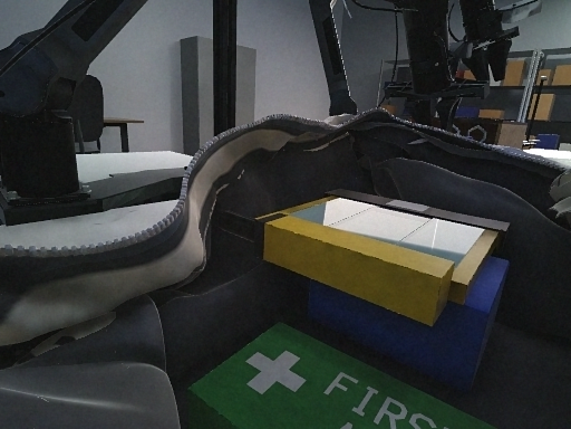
Determine whether pixel (206, 355) is positioned at a distance of less than 0.1 m from the camera. Yes or no? Answer: no
the depth at pixel (253, 173)? Answer: 0.301 m
how far away is pixel (489, 198) from the camera in this shot Answer: 0.264 m
Order pixel (319, 35) and pixel (360, 351) by distance to the camera: which is closest? Answer: pixel (360, 351)
